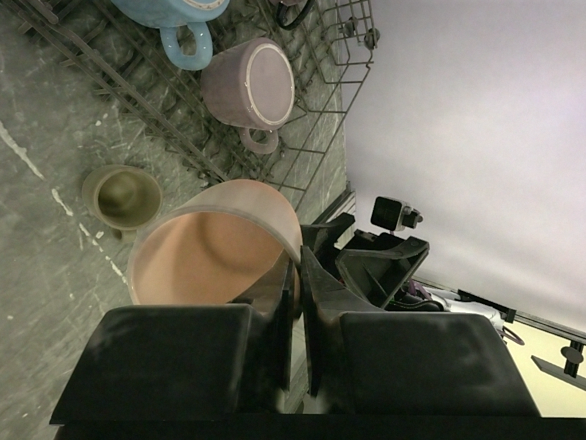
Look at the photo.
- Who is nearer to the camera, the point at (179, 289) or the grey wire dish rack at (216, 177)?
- The nearer one is the point at (179, 289).
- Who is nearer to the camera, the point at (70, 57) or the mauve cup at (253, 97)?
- The nearer one is the point at (70, 57).
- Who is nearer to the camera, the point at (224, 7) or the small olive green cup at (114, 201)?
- The nearer one is the point at (224, 7).
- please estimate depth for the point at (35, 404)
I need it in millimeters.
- The depth is 279 mm.
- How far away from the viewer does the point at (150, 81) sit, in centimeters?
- 28.1 cm or so.
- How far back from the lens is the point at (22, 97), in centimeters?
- It's 22.0 cm away.
